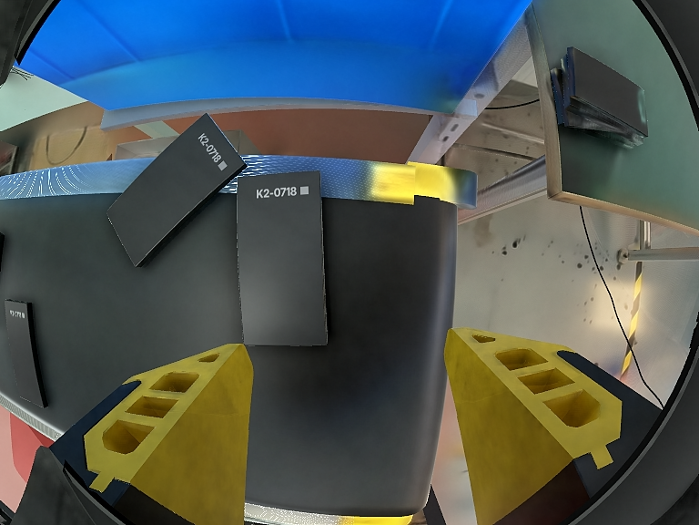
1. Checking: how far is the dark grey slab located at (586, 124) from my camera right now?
roughly 0.175 m
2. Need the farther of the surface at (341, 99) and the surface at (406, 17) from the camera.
the surface at (341, 99)
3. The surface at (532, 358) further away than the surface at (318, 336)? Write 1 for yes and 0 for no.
0
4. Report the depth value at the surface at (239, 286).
roughly 0.156 m
